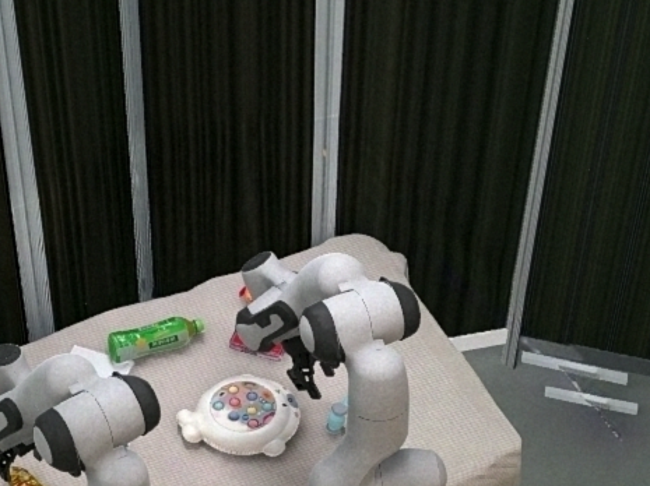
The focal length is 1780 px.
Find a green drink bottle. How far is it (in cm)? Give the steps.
Pixel: (150, 342)
Edges: (109, 349), (197, 327)
Apparent span = √((197 − 109)² + (349 − 327)²) = 91 px
True span ≈ 20.3 cm
Distance = focal length × true span / apparent span = 1780 × 20.3 / 91 = 397.1 cm
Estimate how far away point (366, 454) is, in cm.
317.3
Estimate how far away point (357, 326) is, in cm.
309.6
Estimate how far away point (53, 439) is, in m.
2.89
